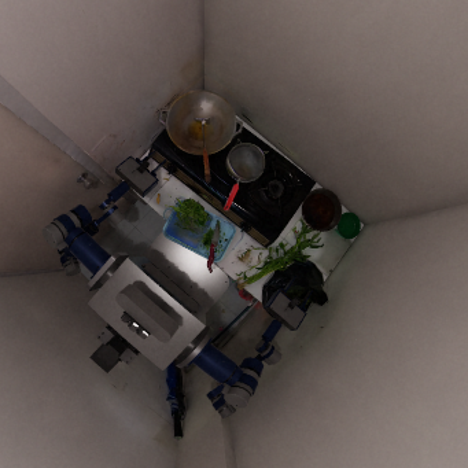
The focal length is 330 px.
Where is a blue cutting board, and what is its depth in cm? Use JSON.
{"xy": [188, 229], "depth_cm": 147.7}
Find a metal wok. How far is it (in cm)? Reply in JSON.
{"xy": [183, 124], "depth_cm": 143.3}
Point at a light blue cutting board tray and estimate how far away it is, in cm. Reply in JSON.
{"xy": [229, 235], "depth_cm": 148.7}
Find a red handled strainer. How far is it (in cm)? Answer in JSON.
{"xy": [247, 158], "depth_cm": 138.2}
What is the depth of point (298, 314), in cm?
116.0
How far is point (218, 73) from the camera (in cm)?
136.3
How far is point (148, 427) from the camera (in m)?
1.105
